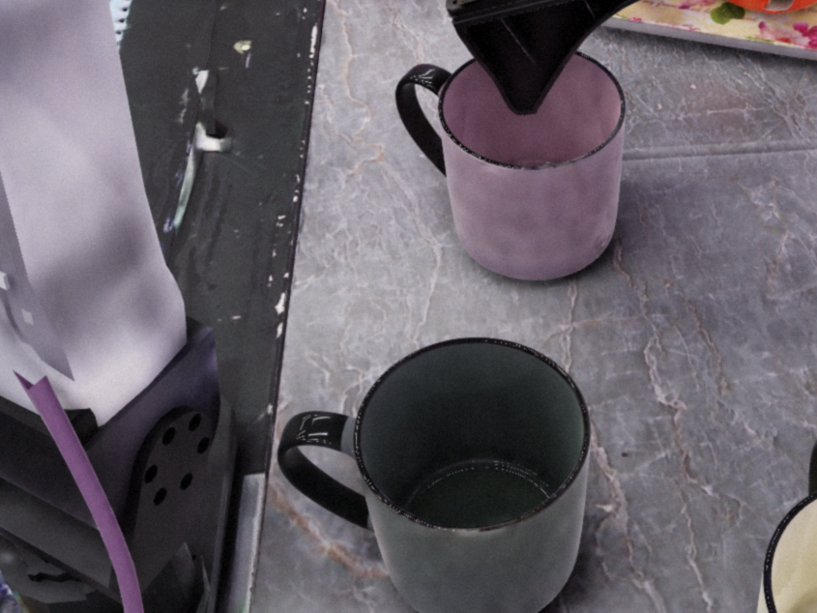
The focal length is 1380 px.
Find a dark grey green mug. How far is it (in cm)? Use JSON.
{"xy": [486, 479], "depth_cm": 60.9}
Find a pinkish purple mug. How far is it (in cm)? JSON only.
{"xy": [515, 217], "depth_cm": 65.6}
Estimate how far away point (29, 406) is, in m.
0.439
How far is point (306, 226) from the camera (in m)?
0.725
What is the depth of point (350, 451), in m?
0.540
